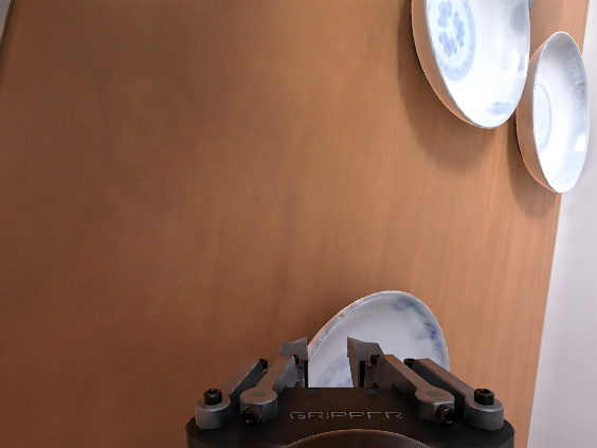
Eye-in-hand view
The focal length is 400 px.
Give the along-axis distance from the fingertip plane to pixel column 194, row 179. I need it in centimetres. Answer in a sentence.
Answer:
Only counting the approach direction, pixel column 194, row 179 is forward of the fingertip plane by 2.4 centimetres.
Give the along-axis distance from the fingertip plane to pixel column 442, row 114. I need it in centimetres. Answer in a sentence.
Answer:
Only counting the approach direction, pixel column 442, row 114 is forward of the fingertip plane by 20.3 centimetres.
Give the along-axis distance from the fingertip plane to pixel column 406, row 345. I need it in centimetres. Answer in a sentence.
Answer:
Only counting the approach direction, pixel column 406, row 345 is forward of the fingertip plane by 13.9 centimetres.
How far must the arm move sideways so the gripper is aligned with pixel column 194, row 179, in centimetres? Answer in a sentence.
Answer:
With respect to the gripper tips, the lateral displacement of pixel column 194, row 179 is 8.1 centimetres left.
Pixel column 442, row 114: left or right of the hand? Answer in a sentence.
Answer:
From the hand's current position, pixel column 442, row 114 is to the right.
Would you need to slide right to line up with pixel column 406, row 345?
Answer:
yes
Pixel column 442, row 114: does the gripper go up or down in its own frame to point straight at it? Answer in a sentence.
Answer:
In the gripper frame, pointing straight at pixel column 442, row 114 requires the gripper to move up.
